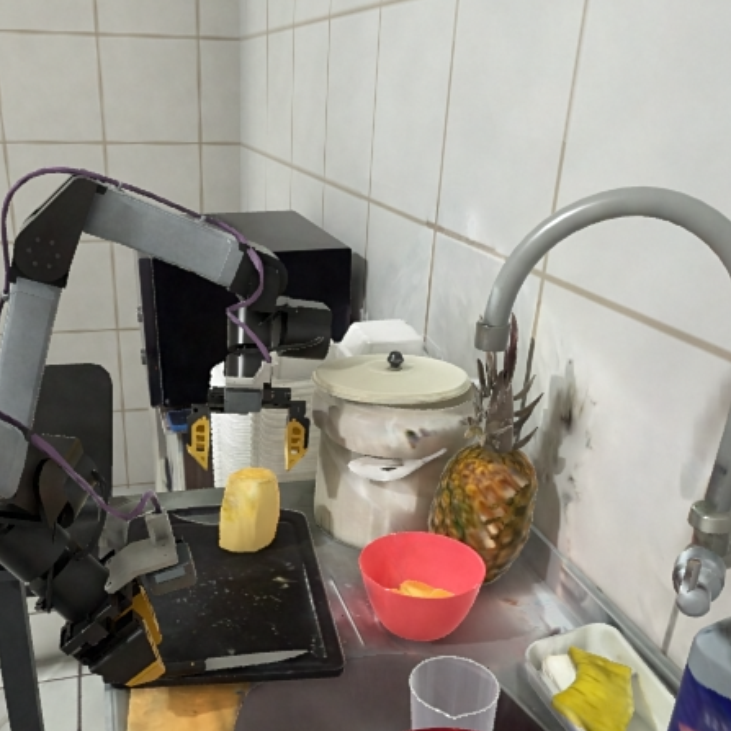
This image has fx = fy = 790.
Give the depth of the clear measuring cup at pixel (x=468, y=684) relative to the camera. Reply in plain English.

78.0 cm.

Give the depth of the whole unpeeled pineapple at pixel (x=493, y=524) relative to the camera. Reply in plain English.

89.8 cm.

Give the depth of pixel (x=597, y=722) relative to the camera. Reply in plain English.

70.6 cm.

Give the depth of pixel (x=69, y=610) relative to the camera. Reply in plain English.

64.6 cm.

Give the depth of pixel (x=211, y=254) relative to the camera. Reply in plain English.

92.1 cm.

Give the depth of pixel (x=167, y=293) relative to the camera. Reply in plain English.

144.1 cm.

